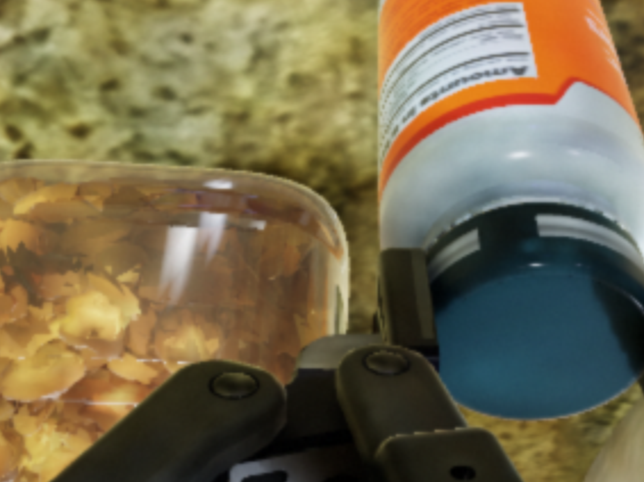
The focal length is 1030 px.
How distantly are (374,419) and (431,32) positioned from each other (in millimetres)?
99

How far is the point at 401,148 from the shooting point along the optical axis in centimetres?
17.8

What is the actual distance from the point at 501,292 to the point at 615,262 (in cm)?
1.8

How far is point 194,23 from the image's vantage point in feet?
0.836

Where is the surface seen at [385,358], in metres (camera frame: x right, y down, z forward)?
(0.008, 0.014, 0.127)

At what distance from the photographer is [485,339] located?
0.524ft

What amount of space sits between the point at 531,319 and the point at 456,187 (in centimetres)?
2.5

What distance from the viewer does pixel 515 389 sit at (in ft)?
0.551

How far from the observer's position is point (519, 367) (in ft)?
0.538

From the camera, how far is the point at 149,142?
281mm

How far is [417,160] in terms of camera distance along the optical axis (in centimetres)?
17.0

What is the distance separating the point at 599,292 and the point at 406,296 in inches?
1.15

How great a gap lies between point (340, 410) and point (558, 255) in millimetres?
44

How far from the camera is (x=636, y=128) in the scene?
177 mm

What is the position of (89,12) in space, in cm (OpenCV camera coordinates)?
(-5.7, -5.7, 25.4)

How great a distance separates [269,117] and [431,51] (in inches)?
3.61

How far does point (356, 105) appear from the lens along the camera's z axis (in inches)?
10.63

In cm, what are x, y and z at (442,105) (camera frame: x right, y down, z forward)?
(2.1, -2.3, 17.4)
